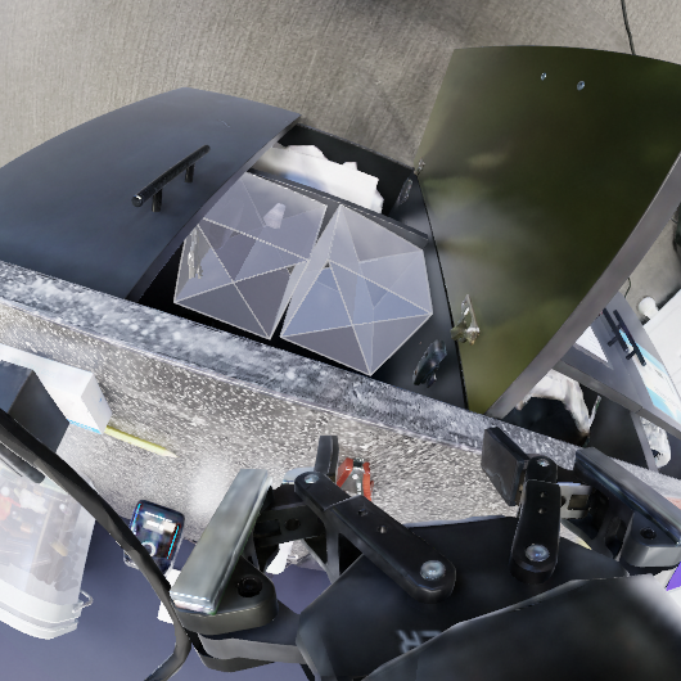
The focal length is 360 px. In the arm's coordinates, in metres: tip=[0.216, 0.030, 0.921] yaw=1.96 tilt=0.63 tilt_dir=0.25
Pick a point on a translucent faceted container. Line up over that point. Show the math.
Translucent faceted container: at (364, 289)
Where the gripper would land: (384, 116)
Gap right in the picture: about -0.033 m
Gap up in the picture: about -0.157 m
Picture right, in the arm's axes = (cos(yaw), sin(yaw)) = (cos(1.96), sin(1.96)) = (-0.379, 0.925)
Picture up, in the arm's axes = (-sin(yaw), cos(yaw)) = (-0.925, -0.379)
Move = gap right * picture right + gap up * picture up = -0.033 * (-0.379, 0.925) + (-0.157) * (-0.925, -0.379) = (0.158, 0.029) m
New position = tip + move = (0.216, 0.030) + (0.158, 0.029) = (0.374, 0.059) m
Length of the move = sqrt(0.158^2 + 0.029^2) = 0.161 m
Lined up before moving (within 0.02 m)? 0.161 >= 0.02, so no
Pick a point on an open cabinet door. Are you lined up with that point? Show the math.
Open cabinet door: at (586, 154)
Where the gripper would land: (384, 116)
Gap right in the picture: about 0.123 m
Gap up in the picture: about 0.113 m, after correcting for the viewing angle (in raw pixels, the point is below the landing spot)
Picture right, in the arm's axes = (cos(yaw), sin(yaw)) = (cos(1.96), sin(1.96)) = (-0.379, 0.925)
Picture up, in the arm's axes = (-sin(yaw), cos(yaw)) = (-0.925, -0.379)
Move = gap right * picture right + gap up * picture up = 0.123 * (-0.379, 0.925) + 0.113 * (-0.925, -0.379) = (-0.151, 0.071) m
New position = tip + move = (0.216, 0.030) + (-0.151, 0.071) = (0.065, 0.101) m
Length of the move = sqrt((-0.151)^2 + 0.071^2) = 0.167 m
Lined up (within 0.02 m)? 0.167 >= 0.02, so no
